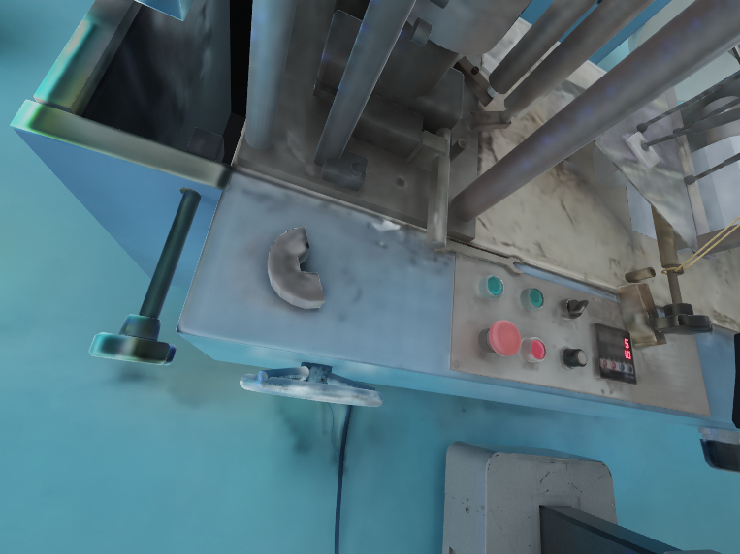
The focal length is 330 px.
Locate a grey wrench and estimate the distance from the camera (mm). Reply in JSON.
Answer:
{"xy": [493, 258], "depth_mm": 421}

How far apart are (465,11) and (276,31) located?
14.5 centimetres

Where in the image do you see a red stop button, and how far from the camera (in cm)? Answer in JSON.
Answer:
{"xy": [507, 334], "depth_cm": 35.8}

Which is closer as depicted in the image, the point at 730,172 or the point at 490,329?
the point at 490,329

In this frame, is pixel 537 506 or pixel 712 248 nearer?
pixel 712 248

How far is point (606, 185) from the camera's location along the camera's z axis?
0.56 metres

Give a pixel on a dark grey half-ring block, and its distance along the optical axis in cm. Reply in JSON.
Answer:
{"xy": [302, 291], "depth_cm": 28.8}

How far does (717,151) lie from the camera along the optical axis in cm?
56.7

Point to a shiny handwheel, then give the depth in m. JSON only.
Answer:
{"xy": [295, 384], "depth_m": 0.343}

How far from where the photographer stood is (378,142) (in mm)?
375

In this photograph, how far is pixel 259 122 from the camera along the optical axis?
28.8 cm

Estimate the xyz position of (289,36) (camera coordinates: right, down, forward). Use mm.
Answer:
(-55, -165, 223)

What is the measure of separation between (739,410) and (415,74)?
1.369ft

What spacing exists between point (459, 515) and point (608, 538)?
1.173 feet

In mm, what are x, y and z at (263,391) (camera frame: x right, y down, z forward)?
(-116, 124, 353)

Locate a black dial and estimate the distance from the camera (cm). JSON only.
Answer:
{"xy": [566, 356], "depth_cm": 41.8}

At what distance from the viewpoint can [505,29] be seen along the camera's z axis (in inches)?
11.05

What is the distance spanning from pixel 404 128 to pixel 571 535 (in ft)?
3.44

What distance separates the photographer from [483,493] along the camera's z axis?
34.49 inches

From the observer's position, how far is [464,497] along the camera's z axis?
0.94 meters

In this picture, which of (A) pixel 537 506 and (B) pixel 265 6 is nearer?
(B) pixel 265 6

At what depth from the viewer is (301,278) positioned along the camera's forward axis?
29.1 cm
